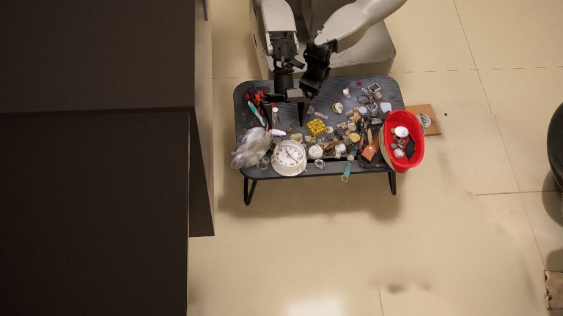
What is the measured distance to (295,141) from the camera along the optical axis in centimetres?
179.5

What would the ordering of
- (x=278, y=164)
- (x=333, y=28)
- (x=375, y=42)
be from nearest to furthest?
1. (x=333, y=28)
2. (x=278, y=164)
3. (x=375, y=42)

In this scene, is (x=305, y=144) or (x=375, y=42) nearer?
(x=305, y=144)

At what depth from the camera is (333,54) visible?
2.09 metres

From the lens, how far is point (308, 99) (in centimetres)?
156.4

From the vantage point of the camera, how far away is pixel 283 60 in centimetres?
151.5

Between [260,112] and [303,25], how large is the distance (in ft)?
1.52

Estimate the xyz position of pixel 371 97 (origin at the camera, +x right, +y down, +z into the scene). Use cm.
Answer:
(31.9, -21.5, 196.1)

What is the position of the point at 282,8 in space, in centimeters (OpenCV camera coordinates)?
(0.3, -42.9, 157.9)

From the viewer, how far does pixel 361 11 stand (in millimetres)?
1629

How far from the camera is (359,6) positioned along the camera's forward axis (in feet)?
5.36

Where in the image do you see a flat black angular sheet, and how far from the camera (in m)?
[410, 148], 1.832 m

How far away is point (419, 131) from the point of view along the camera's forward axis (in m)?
1.81

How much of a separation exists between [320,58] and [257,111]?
0.36 metres

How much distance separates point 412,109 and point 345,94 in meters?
0.42

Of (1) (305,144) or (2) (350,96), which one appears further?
(2) (350,96)

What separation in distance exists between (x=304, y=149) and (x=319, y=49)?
335 millimetres

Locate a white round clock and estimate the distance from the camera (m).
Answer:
[289, 163], 1.762 m

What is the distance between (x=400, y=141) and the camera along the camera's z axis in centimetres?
183.7
